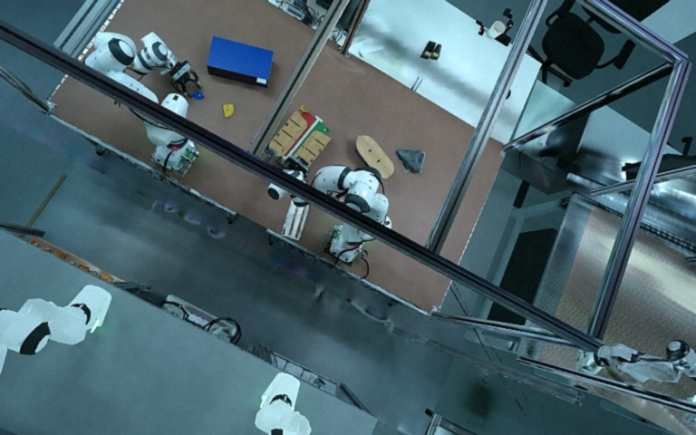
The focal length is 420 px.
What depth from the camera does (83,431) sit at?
6.535ft

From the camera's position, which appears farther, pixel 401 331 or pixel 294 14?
pixel 401 331

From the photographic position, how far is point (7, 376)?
1.952 m

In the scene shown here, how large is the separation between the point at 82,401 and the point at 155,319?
0.482 m

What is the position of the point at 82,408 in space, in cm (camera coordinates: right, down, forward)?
(-127.1, 91.2, 200.3)

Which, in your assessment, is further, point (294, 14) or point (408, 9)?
point (408, 9)

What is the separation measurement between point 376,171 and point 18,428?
2.021m

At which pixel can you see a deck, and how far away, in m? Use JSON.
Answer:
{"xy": [389, 169], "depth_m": 2.425}

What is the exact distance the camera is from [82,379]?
2.019 m

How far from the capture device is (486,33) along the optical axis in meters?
2.843

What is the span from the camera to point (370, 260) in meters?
2.428

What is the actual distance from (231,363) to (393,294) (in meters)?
0.961

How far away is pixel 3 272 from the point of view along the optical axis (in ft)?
6.571

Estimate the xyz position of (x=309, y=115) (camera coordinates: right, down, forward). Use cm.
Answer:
(-21.7, -57.5, 236.5)

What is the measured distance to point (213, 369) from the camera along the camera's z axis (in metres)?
2.159

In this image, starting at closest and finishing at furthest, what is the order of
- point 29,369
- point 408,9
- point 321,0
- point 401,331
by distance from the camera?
point 29,369 → point 321,0 → point 408,9 → point 401,331

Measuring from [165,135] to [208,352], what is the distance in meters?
1.110

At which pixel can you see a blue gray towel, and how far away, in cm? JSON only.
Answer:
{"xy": [410, 160], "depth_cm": 251.8}

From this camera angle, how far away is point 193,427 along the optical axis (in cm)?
210.2

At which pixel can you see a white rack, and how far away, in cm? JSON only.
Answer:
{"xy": [291, 228], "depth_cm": 221.4}

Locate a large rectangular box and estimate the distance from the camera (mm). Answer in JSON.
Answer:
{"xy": [222, 53], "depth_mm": 2286}
